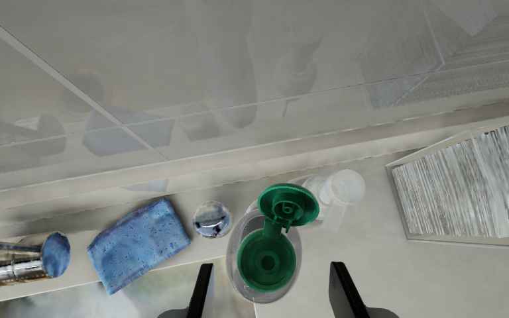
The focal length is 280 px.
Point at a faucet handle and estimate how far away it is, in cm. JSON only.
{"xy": [30, 253], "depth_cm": 26.3}
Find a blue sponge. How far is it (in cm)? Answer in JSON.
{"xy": [133, 256], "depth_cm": 34.0}
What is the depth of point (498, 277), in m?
0.35
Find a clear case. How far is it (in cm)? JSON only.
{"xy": [427, 195], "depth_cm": 30.7}
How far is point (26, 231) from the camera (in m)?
0.36
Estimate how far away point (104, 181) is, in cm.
27.2
